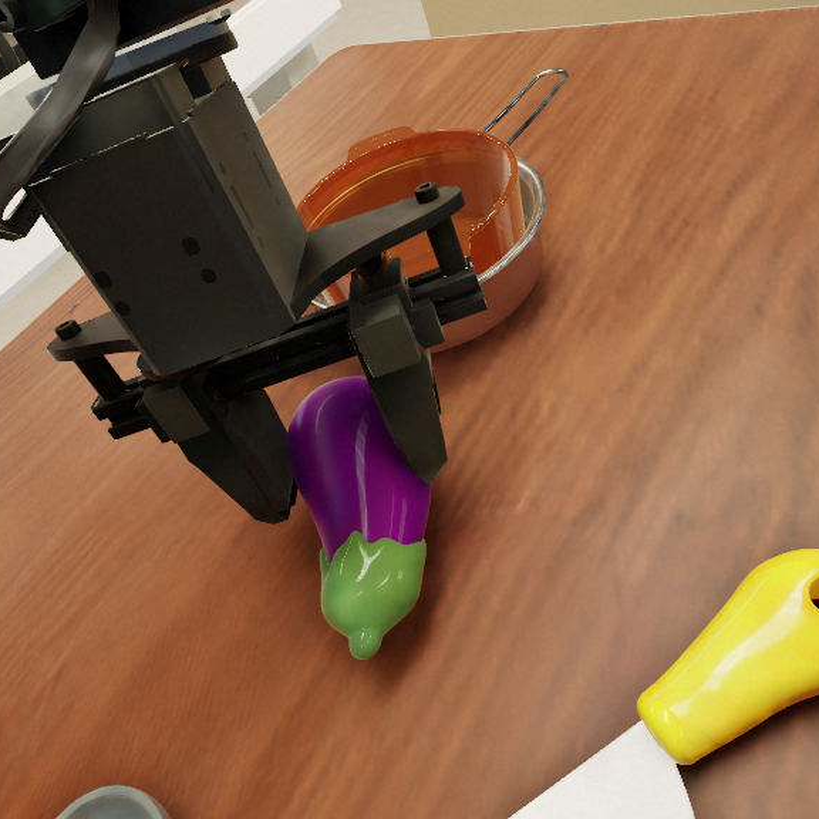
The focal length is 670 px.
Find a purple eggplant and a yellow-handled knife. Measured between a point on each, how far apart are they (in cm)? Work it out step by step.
Purple eggplant: pixel (388, 550), depth ≈ 15.9 cm
Yellow-handled knife: pixel (765, 664), depth ≈ 13.3 cm
Difference across the image ≈ 7.8 cm
Depth difference = 15.9 − 13.3 = 2.6 cm
Distance = √(difference across the image² + depth difference²) = √(7.8² + 2.6²) = 8.2 cm
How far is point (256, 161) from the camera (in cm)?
13.4
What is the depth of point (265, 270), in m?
0.117
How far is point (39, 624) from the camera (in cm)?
21.3
